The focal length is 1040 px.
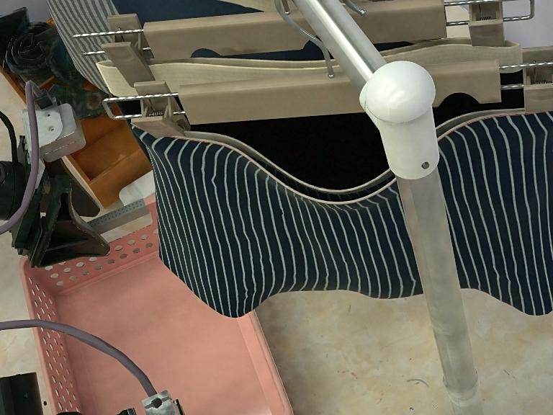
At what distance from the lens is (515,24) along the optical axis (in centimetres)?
115.1

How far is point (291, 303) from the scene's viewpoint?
106.5 centimetres

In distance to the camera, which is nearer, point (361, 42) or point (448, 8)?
point (361, 42)

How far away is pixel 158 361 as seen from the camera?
1.060 meters

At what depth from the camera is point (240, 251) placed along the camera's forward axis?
0.781 metres

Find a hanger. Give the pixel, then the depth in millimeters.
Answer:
(169, 34), 656 millimeters

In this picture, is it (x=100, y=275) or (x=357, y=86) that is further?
(x=100, y=275)

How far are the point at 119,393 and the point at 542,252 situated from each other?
1.601 feet

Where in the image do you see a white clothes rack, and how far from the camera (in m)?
[412,166], 0.497 m

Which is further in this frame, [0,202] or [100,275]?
[100,275]

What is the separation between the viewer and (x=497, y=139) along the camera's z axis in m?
0.633

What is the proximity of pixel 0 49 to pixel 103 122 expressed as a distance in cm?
17.3

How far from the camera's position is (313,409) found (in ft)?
3.274

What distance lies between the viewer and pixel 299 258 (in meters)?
0.773

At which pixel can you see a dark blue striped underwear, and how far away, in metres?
[304, 243], 0.753 metres

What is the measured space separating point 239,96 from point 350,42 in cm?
12.2

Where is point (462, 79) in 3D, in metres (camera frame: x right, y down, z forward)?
(0.105, -0.072, 0.587)

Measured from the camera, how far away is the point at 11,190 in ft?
3.200

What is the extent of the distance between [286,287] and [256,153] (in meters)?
0.189

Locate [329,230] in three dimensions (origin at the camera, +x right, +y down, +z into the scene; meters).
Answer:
(0.037, 0.016, 0.719)
